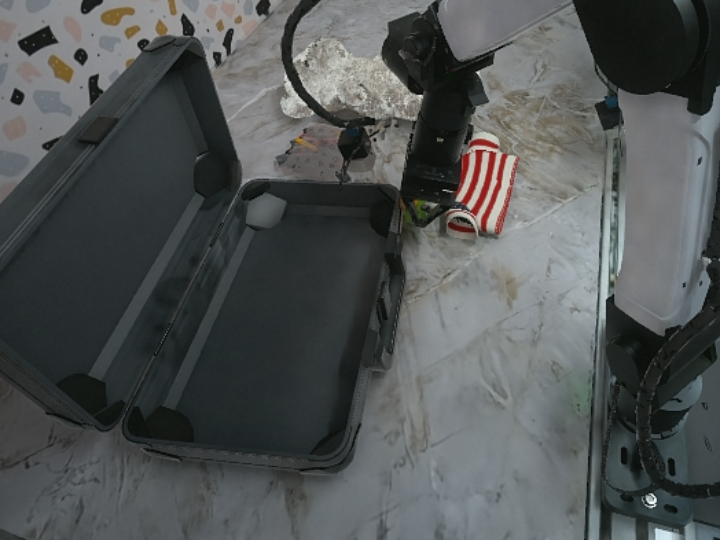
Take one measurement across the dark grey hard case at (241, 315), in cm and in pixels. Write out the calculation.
Physical size: about 33.1 cm
Edge pixels: (37, 163), (364, 407)
Size in pixels = sqrt((364 - 37)^2 + (407 - 163)^2) = 408 px
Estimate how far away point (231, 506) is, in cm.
47.0
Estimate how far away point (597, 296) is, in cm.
60.6
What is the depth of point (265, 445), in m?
0.501
